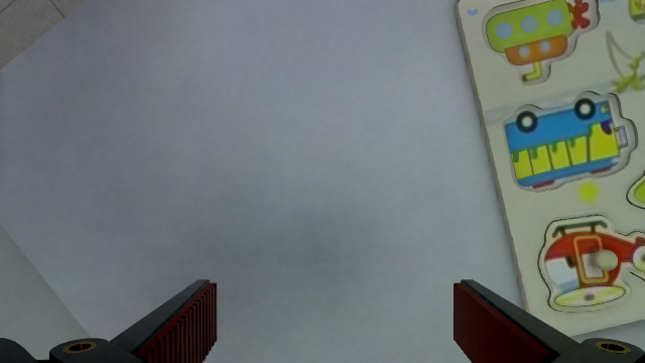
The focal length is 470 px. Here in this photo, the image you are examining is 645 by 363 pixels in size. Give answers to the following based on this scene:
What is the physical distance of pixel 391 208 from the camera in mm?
308

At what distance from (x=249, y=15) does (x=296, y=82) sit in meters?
0.054

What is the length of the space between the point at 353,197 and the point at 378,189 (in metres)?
0.017

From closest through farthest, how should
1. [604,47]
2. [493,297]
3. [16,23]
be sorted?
[493,297], [604,47], [16,23]

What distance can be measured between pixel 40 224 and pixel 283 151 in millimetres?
168

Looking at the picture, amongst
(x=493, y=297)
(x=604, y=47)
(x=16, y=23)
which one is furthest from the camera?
(x=16, y=23)

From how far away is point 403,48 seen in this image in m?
0.306

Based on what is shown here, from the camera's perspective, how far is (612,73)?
0.979 ft

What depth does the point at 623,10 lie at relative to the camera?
29.8 cm

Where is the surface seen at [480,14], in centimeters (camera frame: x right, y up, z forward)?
(10.1, 10.7, 29.9)

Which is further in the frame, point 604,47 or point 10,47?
point 10,47

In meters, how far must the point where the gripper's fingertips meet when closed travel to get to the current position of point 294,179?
0.133

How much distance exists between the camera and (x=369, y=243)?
1.011ft

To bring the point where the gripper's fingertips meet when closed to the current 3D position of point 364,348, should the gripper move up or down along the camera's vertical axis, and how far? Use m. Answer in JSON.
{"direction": "down", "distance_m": 0.063}

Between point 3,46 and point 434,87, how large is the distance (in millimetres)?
1112

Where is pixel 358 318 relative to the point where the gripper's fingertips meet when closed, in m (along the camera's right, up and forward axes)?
(0.019, -0.043, 0.122)

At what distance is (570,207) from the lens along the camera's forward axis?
0.300 metres

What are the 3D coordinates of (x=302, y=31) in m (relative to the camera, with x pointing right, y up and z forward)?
(-0.013, 0.098, 0.307)

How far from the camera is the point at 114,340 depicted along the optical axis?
0.362 ft

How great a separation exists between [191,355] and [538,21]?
287mm

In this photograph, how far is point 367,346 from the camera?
30.9cm

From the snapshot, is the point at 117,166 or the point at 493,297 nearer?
the point at 493,297

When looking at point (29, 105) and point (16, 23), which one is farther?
point (16, 23)

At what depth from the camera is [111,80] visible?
0.308m

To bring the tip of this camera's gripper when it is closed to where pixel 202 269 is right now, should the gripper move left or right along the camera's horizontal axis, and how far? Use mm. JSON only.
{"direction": "left", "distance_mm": 85}

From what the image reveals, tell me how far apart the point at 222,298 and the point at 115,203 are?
9.5cm

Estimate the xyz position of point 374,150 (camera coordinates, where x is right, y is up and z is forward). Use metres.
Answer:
(0.034, 0.020, 0.307)
